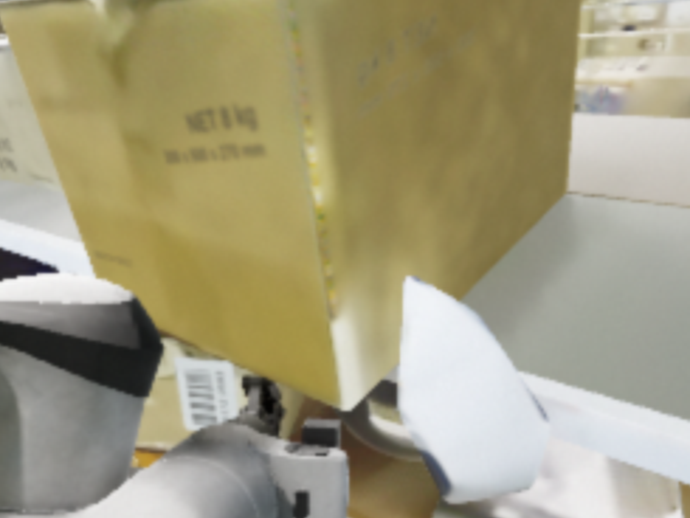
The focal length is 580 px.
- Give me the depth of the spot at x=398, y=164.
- ~15.8in
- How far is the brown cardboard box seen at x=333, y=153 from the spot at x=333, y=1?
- ~3.1in
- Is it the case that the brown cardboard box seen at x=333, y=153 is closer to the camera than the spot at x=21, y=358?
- no
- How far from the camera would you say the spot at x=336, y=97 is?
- ~13.1in
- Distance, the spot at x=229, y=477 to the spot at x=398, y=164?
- ~9.0in
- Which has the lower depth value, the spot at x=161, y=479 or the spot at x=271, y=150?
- the spot at x=161, y=479
